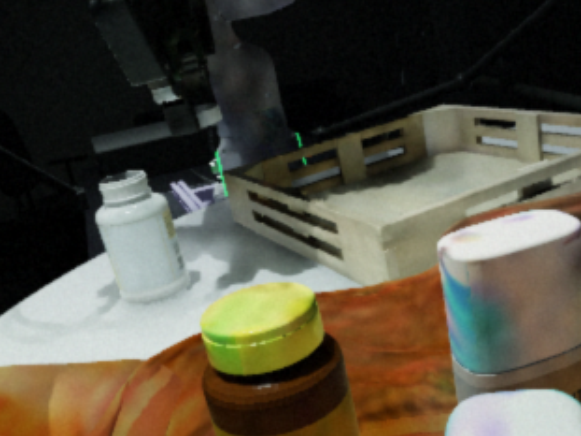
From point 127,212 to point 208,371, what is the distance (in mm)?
319

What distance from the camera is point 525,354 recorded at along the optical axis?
0.705ft

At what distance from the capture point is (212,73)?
1.13 metres

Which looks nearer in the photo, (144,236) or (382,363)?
(382,363)

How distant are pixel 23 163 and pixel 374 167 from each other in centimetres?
79.5

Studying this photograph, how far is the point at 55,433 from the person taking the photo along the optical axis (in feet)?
0.65

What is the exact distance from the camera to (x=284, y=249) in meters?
0.61

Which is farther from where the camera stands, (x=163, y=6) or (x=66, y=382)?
(x=163, y=6)

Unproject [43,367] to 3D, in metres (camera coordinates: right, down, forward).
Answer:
(-0.071, 0.044, 0.201)

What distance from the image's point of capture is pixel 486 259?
204mm

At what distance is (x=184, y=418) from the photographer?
25.7 cm

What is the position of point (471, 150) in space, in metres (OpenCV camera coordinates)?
(0.205, -0.075, 0.775)

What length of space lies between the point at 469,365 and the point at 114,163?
1.58 m

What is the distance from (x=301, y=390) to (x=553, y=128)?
2.315ft

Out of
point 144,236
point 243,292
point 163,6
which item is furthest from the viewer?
point 144,236

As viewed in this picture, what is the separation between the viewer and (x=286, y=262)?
0.57m

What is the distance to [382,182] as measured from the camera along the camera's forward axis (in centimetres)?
73.7
